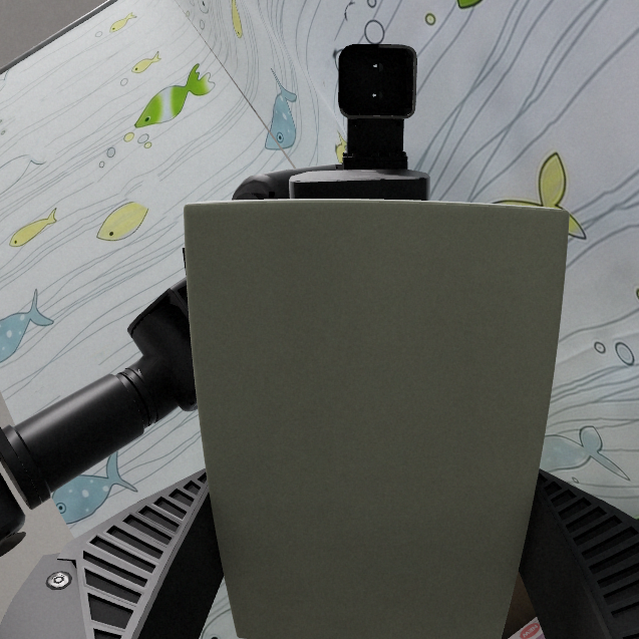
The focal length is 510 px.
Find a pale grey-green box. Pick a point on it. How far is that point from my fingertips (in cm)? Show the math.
Where the fingertips would meet: at (372, 495), depth ≈ 13.6 cm
Pale grey-green box: at (421, 487), depth ≈ 11.0 cm
Ahead = object depth − fingertip depth = 11.0 − 13.6 = -2.6 cm
Right of the fingertips ≈ 1.1 cm
Down from the fingertips ≈ -1.0 cm
Total distance = √(ahead² + right² + down²) = √((-2.6)² + 1.1² + (-1.0)²) = 3.0 cm
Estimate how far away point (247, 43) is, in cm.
60.9
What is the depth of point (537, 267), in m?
0.097
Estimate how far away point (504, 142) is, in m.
0.334
